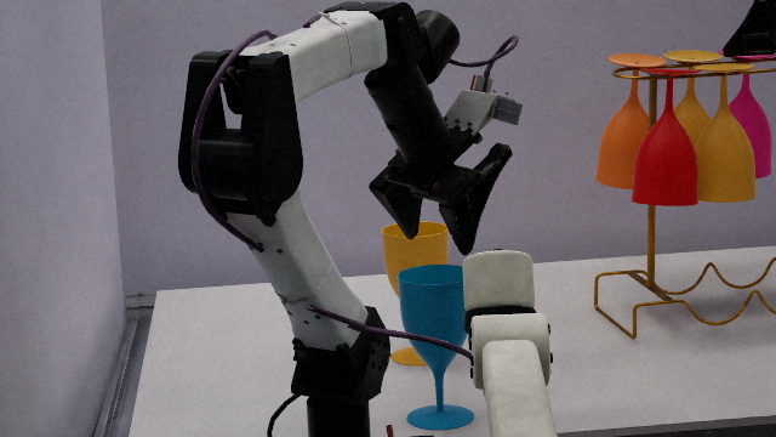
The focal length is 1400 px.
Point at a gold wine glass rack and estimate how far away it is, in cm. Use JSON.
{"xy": [660, 293], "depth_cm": 182.0}
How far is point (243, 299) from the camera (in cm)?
205.5
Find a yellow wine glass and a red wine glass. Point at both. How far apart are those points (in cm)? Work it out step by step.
Yellow wine glass: at (717, 177), depth ≈ 173.5 cm
Red wine glass: at (656, 182), depth ≈ 171.4 cm
Offset in the image plane ≈ 8.0 cm
Depth offset = 173.5 − 171.4 = 2.1 cm
Distance = √(offset in the image plane² + depth offset²) = √(8.0² + 2.1²) = 8.3 cm
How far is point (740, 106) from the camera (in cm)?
186.6
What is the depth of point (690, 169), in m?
1.717
